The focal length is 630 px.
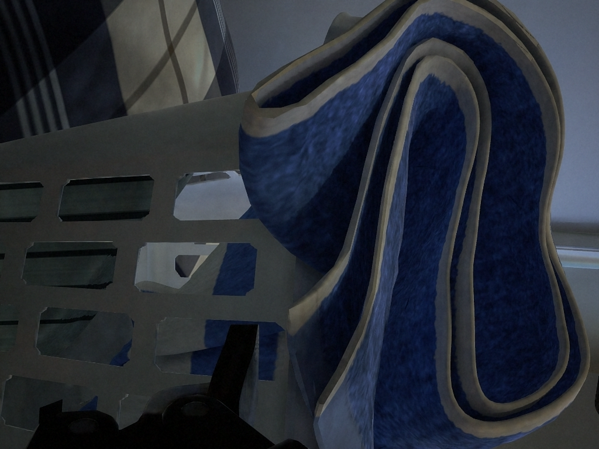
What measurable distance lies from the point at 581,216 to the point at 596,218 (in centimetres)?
3.6

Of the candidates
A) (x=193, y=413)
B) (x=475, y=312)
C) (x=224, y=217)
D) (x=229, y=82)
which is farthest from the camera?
(x=229, y=82)

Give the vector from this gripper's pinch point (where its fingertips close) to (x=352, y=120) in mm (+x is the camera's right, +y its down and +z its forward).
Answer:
(-17, -64, 24)

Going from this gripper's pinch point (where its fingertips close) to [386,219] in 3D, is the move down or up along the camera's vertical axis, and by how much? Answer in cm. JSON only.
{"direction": "up", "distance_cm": 3.4}

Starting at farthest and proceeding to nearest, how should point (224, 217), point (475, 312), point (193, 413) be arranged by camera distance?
point (224, 217) > point (475, 312) > point (193, 413)

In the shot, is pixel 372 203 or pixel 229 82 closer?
pixel 372 203

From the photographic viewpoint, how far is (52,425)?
0.351 ft

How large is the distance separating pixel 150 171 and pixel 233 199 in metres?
0.30

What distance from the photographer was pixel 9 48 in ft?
1.16

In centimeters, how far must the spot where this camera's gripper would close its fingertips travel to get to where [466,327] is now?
4.7

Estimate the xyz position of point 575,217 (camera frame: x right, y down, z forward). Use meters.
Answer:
(0.677, -0.017, 1.541)

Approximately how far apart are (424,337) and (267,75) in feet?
4.06

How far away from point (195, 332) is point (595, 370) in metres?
1.90

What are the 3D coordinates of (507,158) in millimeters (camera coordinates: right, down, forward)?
(88, -28, 265)

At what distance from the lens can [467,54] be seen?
245mm

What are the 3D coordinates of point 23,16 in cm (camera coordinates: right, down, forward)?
(-15.7, -11.8, 35.7)

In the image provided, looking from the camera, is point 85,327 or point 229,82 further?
point 229,82

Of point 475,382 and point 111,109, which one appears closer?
point 475,382

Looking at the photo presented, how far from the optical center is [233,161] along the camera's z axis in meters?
0.28

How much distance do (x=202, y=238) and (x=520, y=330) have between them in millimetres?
142

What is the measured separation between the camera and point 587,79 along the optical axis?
126.6cm

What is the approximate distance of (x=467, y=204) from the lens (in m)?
0.25

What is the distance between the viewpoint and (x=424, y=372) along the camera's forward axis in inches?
8.53

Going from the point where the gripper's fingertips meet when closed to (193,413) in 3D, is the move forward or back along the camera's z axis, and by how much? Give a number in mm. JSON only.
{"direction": "back", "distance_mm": 59}

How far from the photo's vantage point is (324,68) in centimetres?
18.1

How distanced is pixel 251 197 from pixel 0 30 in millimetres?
235

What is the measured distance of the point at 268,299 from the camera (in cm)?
25.1
